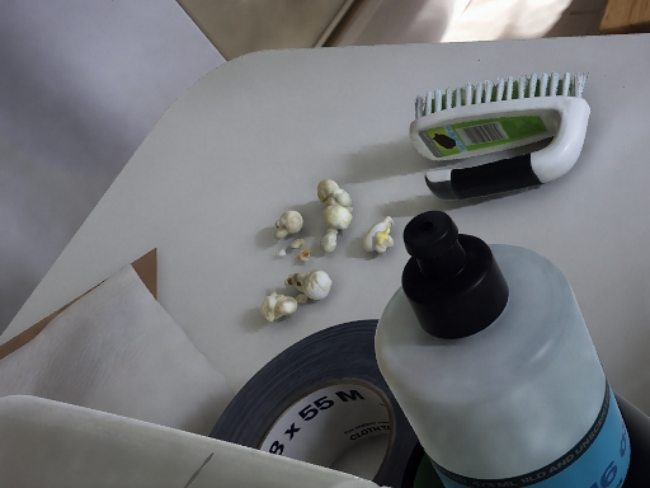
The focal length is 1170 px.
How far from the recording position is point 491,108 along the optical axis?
0.654 m

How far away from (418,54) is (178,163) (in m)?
0.210

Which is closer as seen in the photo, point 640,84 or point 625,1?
point 640,84

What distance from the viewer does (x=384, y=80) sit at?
0.803 metres

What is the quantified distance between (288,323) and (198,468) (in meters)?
0.518

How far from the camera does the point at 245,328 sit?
2.343ft

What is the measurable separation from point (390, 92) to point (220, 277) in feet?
0.559

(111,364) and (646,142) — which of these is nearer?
(646,142)

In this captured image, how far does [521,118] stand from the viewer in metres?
0.656

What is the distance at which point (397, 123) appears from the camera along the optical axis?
761mm

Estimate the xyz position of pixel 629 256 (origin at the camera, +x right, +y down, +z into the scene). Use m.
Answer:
(0.151, 0.006, 0.578)

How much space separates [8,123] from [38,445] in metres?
1.364

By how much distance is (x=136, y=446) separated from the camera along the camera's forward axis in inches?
7.39

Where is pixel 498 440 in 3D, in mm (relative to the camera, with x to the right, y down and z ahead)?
(50, 56, 334)

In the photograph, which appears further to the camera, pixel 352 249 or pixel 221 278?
pixel 221 278

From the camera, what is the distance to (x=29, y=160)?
1.530 meters

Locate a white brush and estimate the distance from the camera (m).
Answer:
(442,131), 0.677 m

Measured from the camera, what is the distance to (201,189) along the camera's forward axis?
847 millimetres
